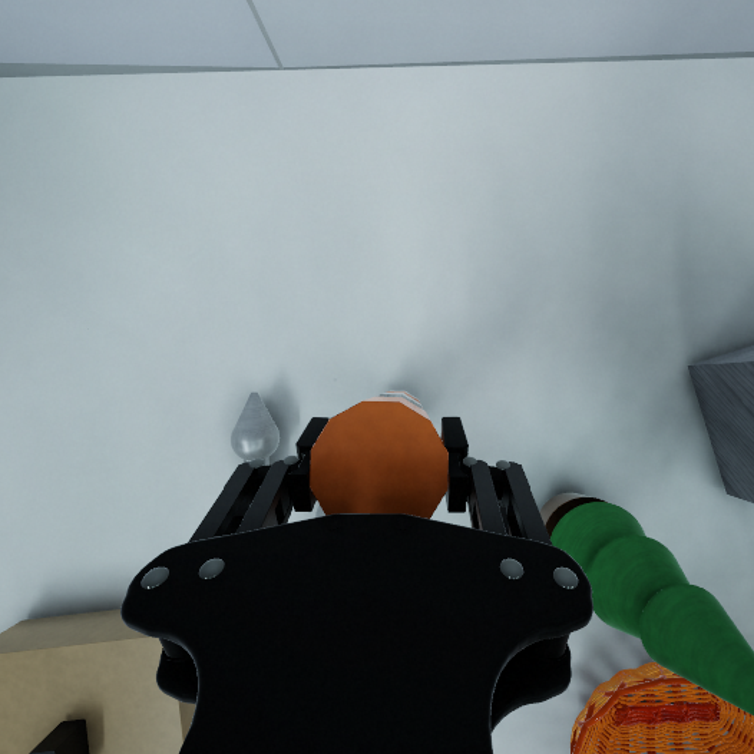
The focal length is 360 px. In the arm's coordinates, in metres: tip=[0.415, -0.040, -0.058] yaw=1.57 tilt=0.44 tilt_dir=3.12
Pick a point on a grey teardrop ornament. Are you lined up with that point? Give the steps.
Grey teardrop ornament: pixel (258, 443)
Where the gripper would land: (388, 435)
Offset right in the picture ~ -0.095 m
Offset up in the picture ~ -0.019 m
Picture right, in the arm's axes = (cos(yaw), sin(yaw)) = (cos(1.57), sin(1.57)) = (0.001, 1.000)
Picture up, in the arm's axes = (-sin(yaw), cos(yaw)) = (-1.000, 0.001)
Move = offset right * picture right + offset up * picture up = -0.095 * (0.001, 1.000) + (-0.019) * (-1.000, 0.001) = (0.019, -0.095) m
New position = tip + move = (0.415, -0.040) + (0.019, -0.095) = (0.434, -0.135) m
Distance to move = sqrt(0.019**2 + (-0.095)**2) = 0.097 m
Lined up (within 0.02 m)? 0.097 >= 0.02, so no
